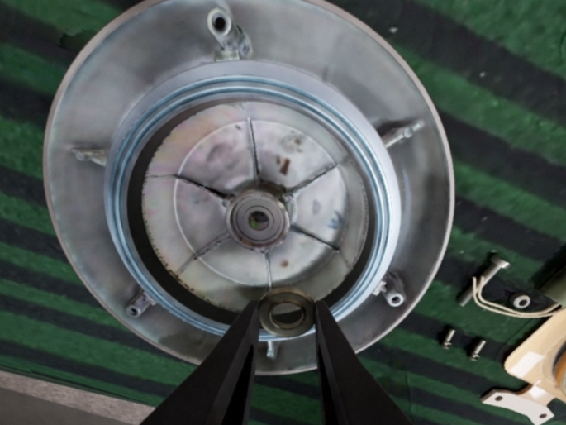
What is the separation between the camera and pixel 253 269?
15.9 centimetres

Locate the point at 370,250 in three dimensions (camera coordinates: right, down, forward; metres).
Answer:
(0.047, 0.020, 0.111)

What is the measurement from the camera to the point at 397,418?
39 mm

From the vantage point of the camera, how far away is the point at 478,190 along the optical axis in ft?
0.449

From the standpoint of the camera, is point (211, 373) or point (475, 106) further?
point (475, 106)

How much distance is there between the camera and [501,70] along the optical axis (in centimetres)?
11.6

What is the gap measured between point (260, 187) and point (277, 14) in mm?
77

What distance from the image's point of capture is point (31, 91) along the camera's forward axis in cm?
14.1

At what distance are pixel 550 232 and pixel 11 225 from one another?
387 millimetres

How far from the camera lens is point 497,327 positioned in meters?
0.169

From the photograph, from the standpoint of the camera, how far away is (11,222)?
171 millimetres

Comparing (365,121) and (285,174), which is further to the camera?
(285,174)

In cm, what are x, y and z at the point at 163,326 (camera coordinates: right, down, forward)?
(-7.8, 7.5, 14.7)

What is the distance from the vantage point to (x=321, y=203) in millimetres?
140

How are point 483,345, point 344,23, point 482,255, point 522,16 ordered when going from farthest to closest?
point 483,345 → point 482,255 → point 522,16 → point 344,23

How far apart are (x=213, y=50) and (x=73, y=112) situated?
69 millimetres

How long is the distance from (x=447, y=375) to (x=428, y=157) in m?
0.216
